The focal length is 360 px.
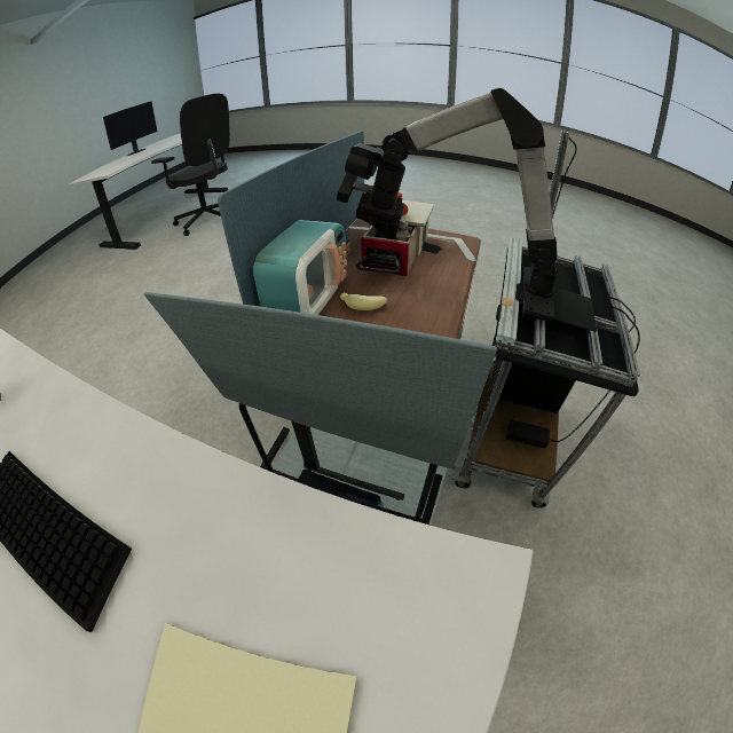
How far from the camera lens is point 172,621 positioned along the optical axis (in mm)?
288

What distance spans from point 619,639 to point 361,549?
3.586 feet

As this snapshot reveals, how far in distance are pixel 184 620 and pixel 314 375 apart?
452 mm

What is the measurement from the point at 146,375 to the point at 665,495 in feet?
7.768

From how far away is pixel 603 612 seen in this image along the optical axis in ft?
2.584

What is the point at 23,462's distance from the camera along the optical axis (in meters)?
0.407

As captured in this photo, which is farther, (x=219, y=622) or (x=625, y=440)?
(x=625, y=440)

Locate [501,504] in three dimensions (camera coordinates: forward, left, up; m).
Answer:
(1.099, -0.451, -0.463)

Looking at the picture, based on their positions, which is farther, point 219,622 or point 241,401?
point 241,401

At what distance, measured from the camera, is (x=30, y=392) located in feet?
1.696

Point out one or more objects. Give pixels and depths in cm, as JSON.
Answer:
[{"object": "yellow banana", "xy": [368, 301], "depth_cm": 72.6}, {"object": "drawer box", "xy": [417, 211], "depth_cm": 88.4}, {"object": "computer keyboard", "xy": [48, 529], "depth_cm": 32.1}, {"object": "toy microwave", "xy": [290, 283], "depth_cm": 62.7}]

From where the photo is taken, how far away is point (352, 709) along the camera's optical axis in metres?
0.236

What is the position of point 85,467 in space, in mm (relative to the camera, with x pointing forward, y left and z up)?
(415, 422, -152)

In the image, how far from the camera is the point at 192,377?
5.000 feet

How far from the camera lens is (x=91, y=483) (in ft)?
1.306

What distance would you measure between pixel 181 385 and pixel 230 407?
0.303 m

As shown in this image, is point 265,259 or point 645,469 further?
point 645,469

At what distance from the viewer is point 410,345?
500 millimetres
